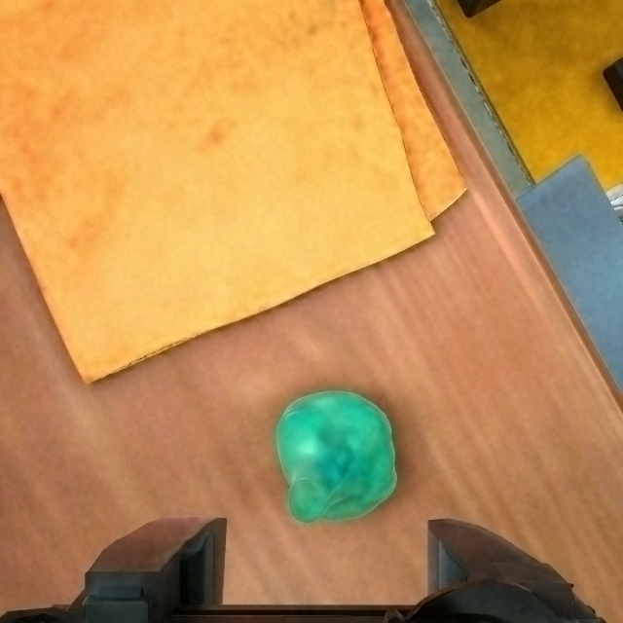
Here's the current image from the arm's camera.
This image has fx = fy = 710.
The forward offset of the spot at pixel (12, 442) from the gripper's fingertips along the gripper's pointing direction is 111mm.
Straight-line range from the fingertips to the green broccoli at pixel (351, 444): 79mm.
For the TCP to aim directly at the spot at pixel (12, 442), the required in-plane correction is 122mm left and 11mm up.
